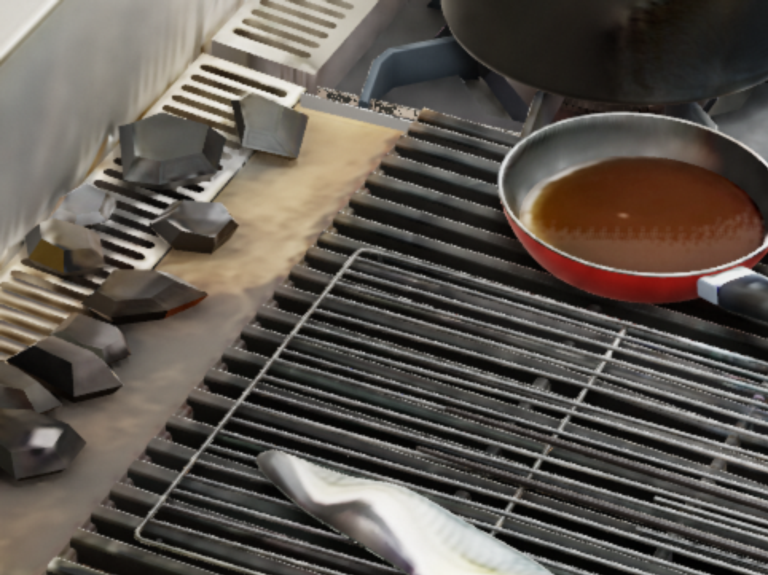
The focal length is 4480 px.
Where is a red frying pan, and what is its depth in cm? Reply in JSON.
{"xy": [713, 215], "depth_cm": 289.1}
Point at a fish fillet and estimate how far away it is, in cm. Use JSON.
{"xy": [391, 524], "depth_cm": 257.5}
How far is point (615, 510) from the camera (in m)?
2.625
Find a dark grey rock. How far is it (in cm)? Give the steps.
Pixel: (211, 225)
Endpoints: (173, 248), (218, 202)
Size in the image = sqrt((218 - 173)^2 + (248 - 202)^2) = 64 px
Real size ≈ 4.3 cm
Depth = focal length * real size / size in the image = 4480 * 4.3 / 64 = 301.0 cm
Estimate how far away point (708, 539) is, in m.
2.611
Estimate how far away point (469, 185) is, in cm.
292.3
